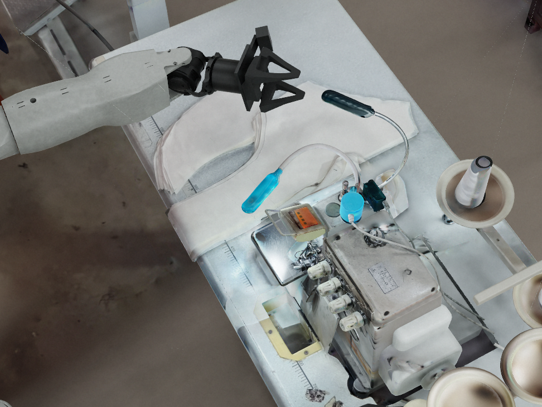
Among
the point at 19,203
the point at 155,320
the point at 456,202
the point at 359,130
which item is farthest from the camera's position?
the point at 19,203

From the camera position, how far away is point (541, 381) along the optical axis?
1470 millimetres

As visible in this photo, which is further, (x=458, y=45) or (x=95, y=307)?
(x=458, y=45)

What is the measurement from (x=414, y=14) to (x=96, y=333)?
54.49 inches

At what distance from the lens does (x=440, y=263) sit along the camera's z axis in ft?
5.948

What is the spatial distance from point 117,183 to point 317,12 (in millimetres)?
928

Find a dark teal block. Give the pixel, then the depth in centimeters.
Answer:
(381, 202), 157.9 centimeters

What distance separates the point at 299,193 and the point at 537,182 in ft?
3.765

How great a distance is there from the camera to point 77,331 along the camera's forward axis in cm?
256.0

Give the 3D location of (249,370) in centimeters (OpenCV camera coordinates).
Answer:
(-5.4, 41.8, 250.4)

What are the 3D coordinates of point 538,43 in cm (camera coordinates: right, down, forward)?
(81.0, -48.3, 303.0)

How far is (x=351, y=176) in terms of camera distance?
1774 millimetres

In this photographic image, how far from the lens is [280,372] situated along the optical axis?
1.698 m

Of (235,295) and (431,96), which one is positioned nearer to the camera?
(235,295)

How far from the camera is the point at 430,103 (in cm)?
292.0

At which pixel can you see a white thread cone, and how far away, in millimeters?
(468, 194), 1631 millimeters

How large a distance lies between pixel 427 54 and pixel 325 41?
1.019 meters

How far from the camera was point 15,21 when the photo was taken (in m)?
3.026

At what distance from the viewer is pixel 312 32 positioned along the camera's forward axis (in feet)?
6.816
